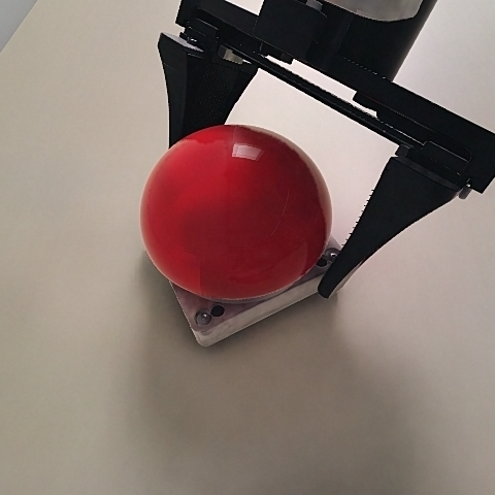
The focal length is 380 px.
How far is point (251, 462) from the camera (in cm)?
16.4
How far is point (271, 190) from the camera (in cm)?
15.0
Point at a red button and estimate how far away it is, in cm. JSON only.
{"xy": [233, 200], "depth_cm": 14.6}
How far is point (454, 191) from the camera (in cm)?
13.0
